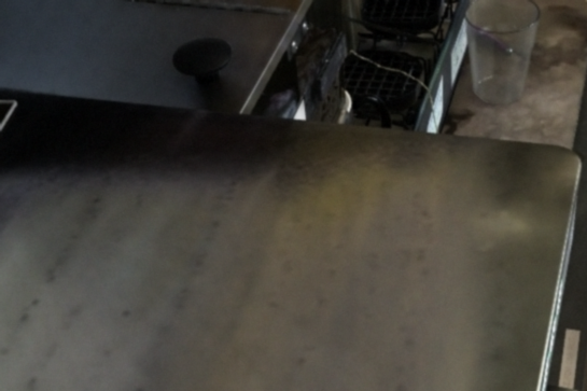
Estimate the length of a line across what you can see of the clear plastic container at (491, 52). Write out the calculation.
Physical size ≈ 7.8 cm
Endpoints: (468, 52), (530, 52)
Apparent size = 530 − 468 = 62 px
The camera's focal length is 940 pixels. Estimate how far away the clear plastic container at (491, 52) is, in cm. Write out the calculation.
Depth = focal length × physical size / apparent size = 940 × 7.8 / 62 = 118.3 cm
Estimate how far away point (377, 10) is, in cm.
124.3
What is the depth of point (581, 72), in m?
1.263
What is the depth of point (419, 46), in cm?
134.2
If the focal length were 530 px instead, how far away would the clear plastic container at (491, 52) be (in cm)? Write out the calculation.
Depth = focal length × physical size / apparent size = 530 × 7.8 / 62 = 66.7 cm
